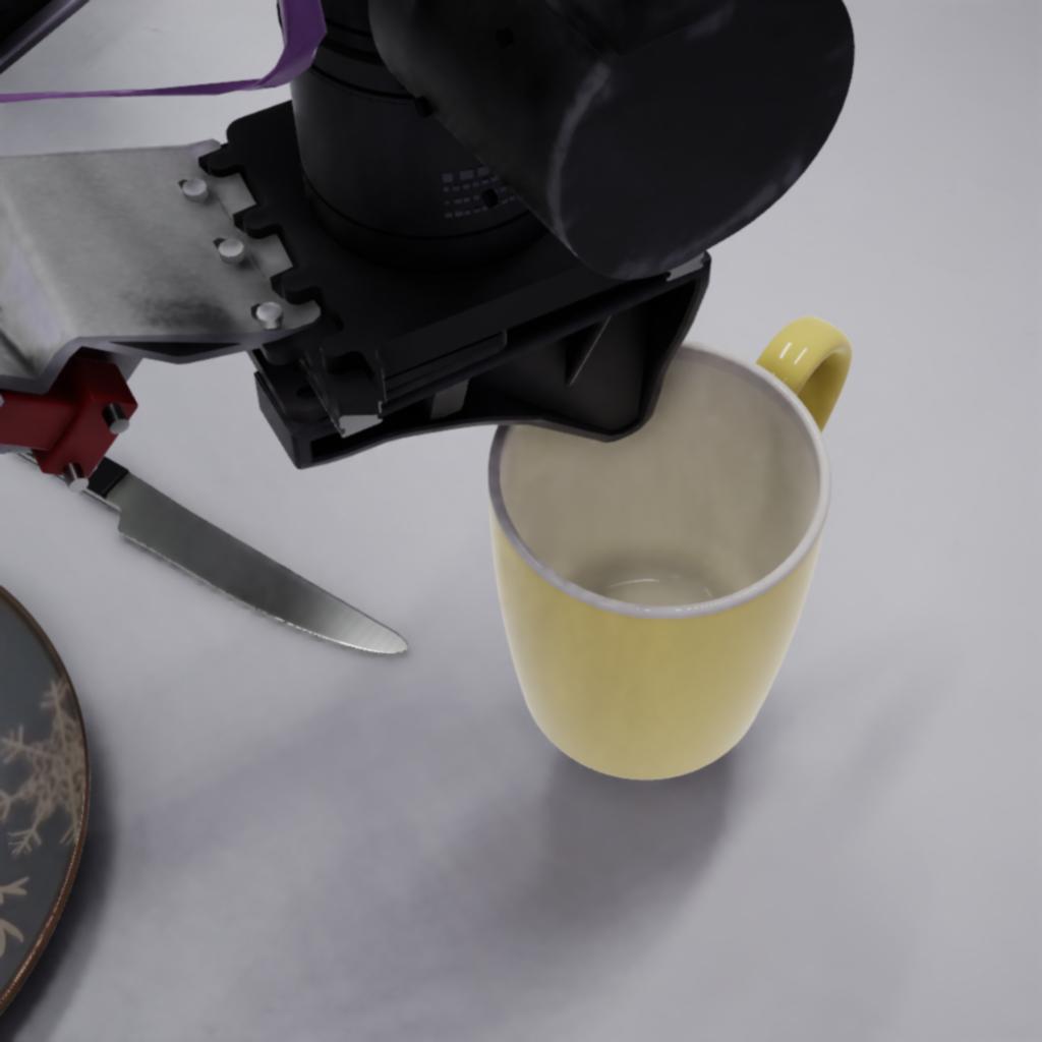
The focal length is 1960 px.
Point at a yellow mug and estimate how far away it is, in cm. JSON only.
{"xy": [609, 563], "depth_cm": 55.8}
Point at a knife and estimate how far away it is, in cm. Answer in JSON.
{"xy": [134, 498], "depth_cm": 63.2}
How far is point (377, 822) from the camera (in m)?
0.56
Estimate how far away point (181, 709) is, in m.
0.59
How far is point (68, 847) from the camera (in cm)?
54.0
